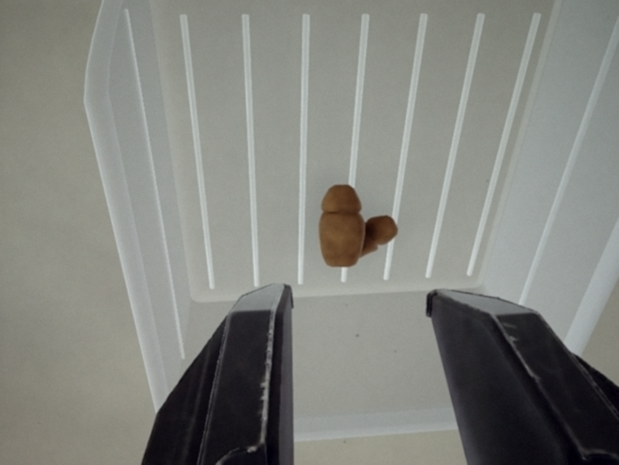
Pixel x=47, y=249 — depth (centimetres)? 15.2 centimetres
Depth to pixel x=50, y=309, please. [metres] 0.165 metres
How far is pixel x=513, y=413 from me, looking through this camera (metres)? 0.067 metres
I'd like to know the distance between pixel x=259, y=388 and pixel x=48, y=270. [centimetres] 11.4 centimetres
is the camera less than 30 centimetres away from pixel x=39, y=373 yes
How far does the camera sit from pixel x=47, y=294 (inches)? 6.3 inches
